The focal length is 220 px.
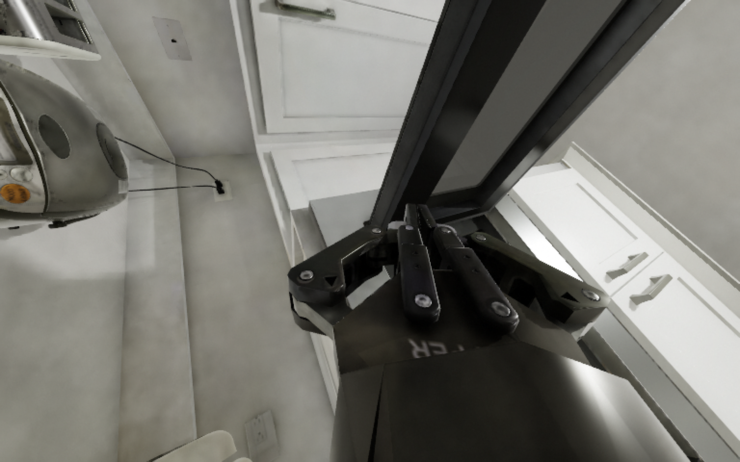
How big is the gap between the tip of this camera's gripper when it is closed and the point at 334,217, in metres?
0.233

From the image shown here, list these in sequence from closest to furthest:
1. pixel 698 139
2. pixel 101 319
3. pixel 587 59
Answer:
pixel 587 59
pixel 101 319
pixel 698 139

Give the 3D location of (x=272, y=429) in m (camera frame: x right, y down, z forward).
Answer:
(-0.288, 0.586, 0.661)

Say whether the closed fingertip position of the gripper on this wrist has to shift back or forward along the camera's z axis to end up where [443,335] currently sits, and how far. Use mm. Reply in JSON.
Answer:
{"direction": "back", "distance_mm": 99}

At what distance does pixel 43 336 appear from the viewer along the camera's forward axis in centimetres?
45.4

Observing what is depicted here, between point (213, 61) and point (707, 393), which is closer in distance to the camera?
point (707, 393)

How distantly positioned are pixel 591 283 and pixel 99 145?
101.4 centimetres

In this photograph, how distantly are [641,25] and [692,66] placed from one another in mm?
942

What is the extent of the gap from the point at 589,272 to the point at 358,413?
26.39 inches

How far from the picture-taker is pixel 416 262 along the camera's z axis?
0.305 feet

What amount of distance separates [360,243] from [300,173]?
768mm

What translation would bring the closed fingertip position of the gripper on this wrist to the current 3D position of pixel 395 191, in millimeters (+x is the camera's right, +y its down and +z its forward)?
(0, -41, 126)

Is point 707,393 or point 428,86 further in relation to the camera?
point 707,393

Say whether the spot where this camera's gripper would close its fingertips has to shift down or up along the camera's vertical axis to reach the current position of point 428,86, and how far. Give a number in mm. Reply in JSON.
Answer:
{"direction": "up", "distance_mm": 125}

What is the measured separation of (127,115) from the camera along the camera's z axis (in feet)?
2.800

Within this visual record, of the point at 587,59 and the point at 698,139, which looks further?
the point at 698,139

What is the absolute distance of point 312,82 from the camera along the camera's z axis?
0.732 metres

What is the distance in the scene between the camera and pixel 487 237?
122 mm

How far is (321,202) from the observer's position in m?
0.393

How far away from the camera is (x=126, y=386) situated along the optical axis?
0.619 m

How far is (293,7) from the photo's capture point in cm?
53.8

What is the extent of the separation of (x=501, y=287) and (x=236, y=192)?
1.194 metres

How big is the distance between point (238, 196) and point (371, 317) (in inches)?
46.04

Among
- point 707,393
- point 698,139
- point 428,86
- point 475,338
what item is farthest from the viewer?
point 698,139

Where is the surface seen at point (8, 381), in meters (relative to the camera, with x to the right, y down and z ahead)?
(-0.613, 0.256, 0.380)

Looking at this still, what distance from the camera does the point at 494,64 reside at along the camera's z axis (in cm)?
20.6

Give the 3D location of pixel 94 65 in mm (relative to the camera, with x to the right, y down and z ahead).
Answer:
(-879, -528, 716)
